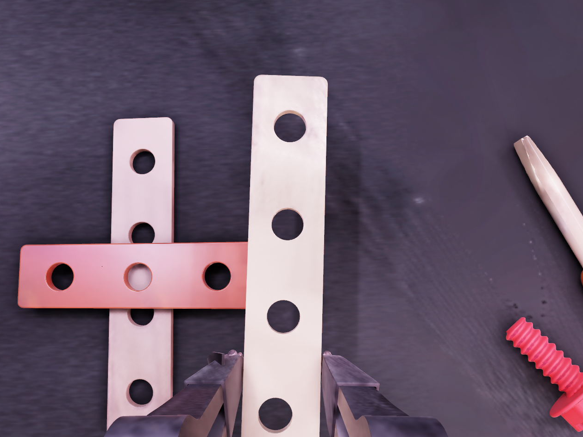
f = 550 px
The camera sees the orange strip at <93, 289> at a depth of 24.9 cm.
Along the camera's viewing axis, the screwdriver at <528, 154> is 25.1 cm out.
In camera coordinates, the light wooden strip at <300, 350> has a depth of 20.0 cm.
In camera coordinates, the red slotted toy screw at <523, 333> has a depth of 24.3 cm.
The spot at <412, 84> appears at a camera distance of 26.9 cm.
The scene depth at the spot at <283, 357> is 20.0 cm.
The estimated depth of the spot at <39, 242> from the camera is 26.4 cm.
